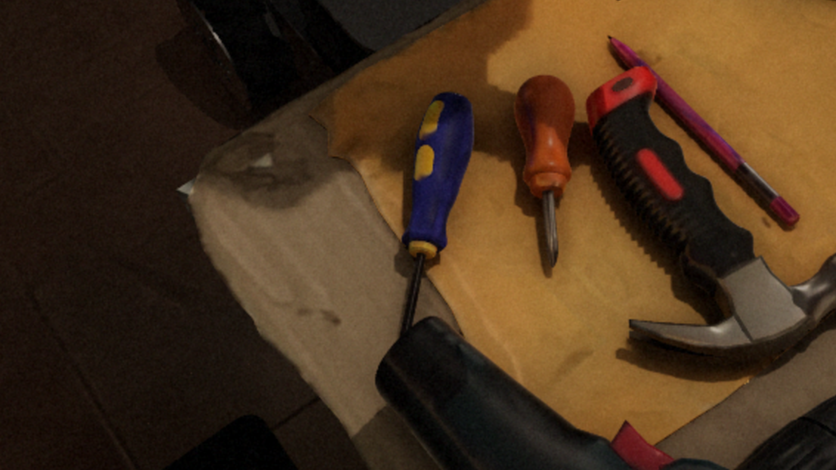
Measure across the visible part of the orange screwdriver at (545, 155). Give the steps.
True size ~ 8.5 cm
Opposite edges: (545, 75), (545, 243)
Apparent size = 243 - 75 = 168 px
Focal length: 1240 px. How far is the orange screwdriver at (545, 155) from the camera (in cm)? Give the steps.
Distance from the camera = focal length * true size / apparent size = 1240 * 8.5 / 168 = 62.7 cm
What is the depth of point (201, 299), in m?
1.547
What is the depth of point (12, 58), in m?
1.763
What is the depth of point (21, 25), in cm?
179.3
